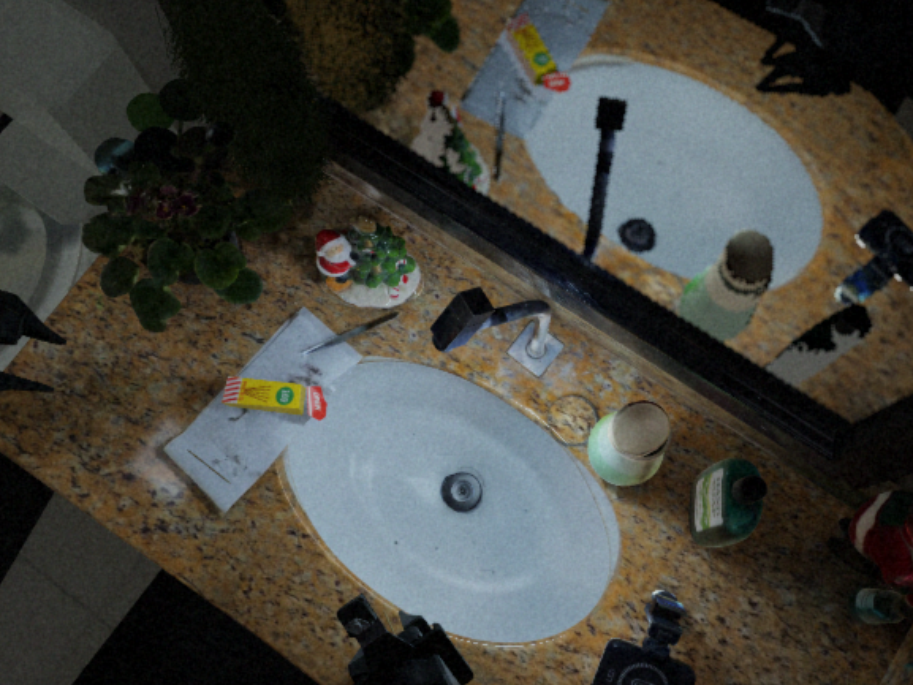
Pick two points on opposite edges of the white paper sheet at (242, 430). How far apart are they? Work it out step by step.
Physical size ≈ 9.9 cm
Endpoints: (212, 400), (273, 461)
Size in pixels = √((273 - 212)² + (461 - 400)²) = 86 px
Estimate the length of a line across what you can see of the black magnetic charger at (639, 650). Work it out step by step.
Physical size ≈ 8.7 cm
Endpoints: (609, 639), (694, 672)
Size in pixels = √((694 - 609)² + (672 - 639)²) = 91 px
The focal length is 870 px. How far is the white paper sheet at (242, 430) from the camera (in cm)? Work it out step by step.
Distance = focal length · physical size / size in pixels = 870 · 9.9 / 86 = 100.2 cm
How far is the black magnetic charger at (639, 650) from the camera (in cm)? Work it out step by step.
Distance = focal length · physical size / size in pixels = 870 · 8.7 / 91 = 83.2 cm
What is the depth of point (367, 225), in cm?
86.2
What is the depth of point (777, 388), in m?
0.792
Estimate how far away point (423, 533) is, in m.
1.065
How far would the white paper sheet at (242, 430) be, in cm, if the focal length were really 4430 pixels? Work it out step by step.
Distance = focal length · physical size / size in pixels = 4430 · 9.9 / 86 = 510.0 cm
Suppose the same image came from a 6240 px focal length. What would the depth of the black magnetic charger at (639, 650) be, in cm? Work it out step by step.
Distance = focal length · physical size / size in pixels = 6240 · 8.7 / 91 = 596.6 cm
